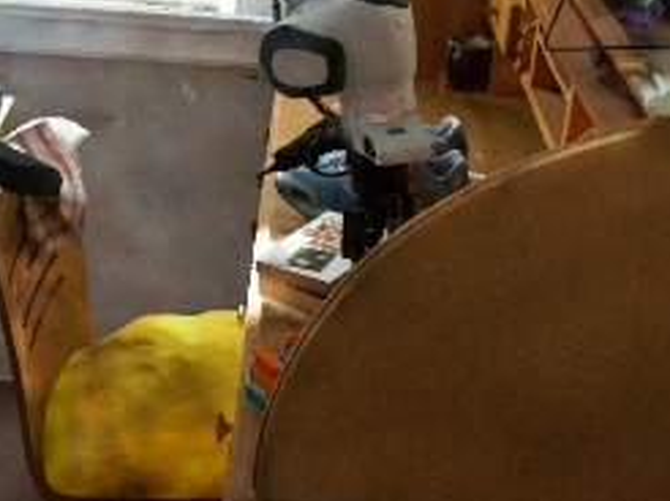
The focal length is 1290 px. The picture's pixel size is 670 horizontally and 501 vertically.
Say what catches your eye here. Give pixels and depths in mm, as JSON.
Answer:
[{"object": "black cup", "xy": [472, 55], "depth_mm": 2172}]

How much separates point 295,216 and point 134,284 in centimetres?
88.5

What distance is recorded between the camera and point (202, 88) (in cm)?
237.5

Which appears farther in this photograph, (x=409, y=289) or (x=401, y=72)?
(x=401, y=72)

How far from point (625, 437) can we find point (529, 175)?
0.896 ft

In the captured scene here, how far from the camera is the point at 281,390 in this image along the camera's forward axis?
1.156 metres

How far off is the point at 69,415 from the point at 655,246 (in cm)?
88.5

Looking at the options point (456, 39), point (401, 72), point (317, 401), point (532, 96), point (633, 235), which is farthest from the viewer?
point (456, 39)

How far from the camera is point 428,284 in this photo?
1.106 meters

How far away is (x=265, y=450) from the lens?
1.183m

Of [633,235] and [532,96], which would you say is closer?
[633,235]

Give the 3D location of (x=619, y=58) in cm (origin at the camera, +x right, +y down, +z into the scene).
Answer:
(24.7, -16.7, 112.9)

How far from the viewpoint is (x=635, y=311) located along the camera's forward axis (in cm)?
111.9

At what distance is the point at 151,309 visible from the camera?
2587 millimetres

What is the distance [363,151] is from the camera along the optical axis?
145.0cm

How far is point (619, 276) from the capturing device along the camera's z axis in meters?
1.104

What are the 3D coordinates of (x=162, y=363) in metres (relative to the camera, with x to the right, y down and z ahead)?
(-0.236, 0.154, 1.769)

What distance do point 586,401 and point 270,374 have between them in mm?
320
